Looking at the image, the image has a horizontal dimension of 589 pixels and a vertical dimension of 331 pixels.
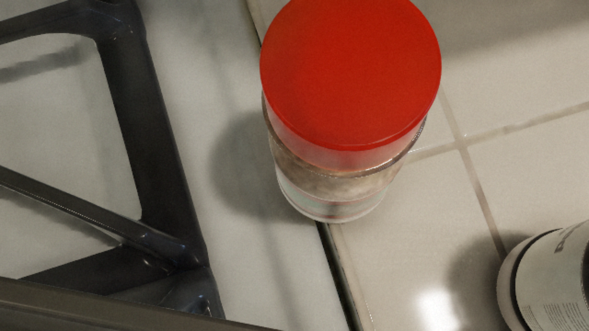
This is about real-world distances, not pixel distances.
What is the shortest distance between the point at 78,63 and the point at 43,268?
0.318 feet

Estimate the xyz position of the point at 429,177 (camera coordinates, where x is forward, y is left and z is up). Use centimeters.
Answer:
(26.7, -5.3, -0.5)

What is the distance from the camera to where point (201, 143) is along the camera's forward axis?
28.2 centimetres

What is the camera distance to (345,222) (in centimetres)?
25.8

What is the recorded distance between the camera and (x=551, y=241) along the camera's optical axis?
214 millimetres

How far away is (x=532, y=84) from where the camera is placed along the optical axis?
0.902 ft

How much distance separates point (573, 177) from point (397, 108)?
14.2cm

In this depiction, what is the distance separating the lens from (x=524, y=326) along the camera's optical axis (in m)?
0.234

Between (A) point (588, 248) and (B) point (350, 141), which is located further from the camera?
(A) point (588, 248)

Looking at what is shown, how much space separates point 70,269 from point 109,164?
56 millimetres

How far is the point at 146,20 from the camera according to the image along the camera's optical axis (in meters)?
0.297

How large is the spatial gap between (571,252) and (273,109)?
0.312ft

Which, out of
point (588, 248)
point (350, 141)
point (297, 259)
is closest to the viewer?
point (350, 141)

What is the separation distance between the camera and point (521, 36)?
0.279 m

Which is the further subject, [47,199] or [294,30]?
[47,199]

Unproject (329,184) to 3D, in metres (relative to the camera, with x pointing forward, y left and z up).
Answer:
(0.203, -0.011, -0.006)

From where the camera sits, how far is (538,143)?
0.269 m
